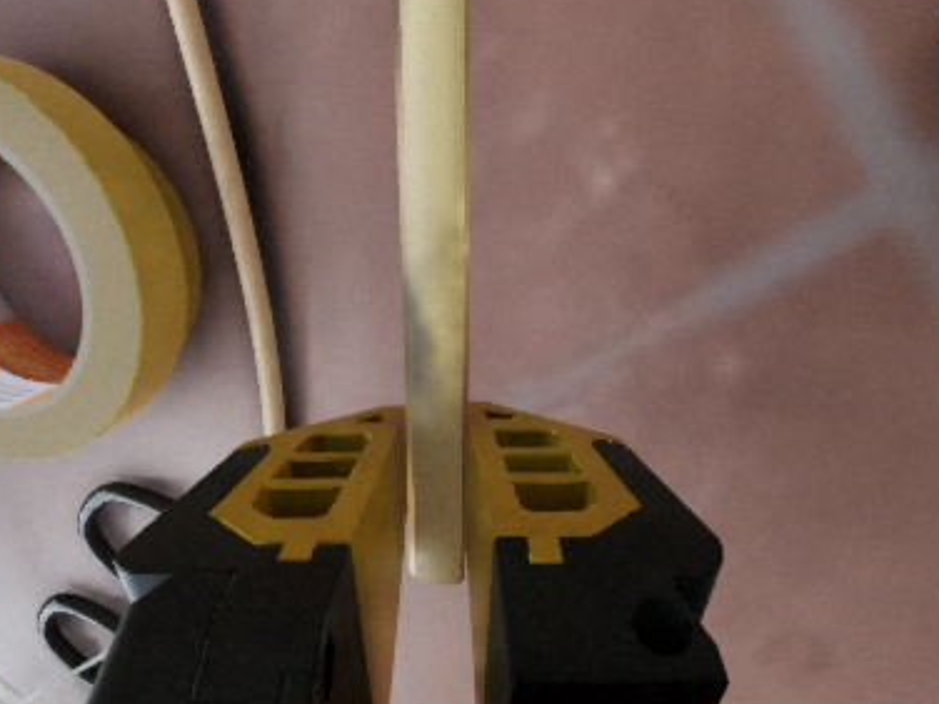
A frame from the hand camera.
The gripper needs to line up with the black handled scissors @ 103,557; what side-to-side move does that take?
12.5 centimeters to the left, approximately.
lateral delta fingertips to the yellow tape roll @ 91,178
Maybe 8.0 centimeters to the left.
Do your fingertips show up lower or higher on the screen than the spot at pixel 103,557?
In the photo, the fingertips appear higher than the spot at pixel 103,557.
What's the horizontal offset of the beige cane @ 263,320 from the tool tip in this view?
Roughly 5.1 centimeters to the left.
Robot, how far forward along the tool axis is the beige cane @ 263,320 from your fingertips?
The beige cane @ 263,320 is 5.1 centimeters ahead.
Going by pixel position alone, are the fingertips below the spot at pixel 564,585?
No.
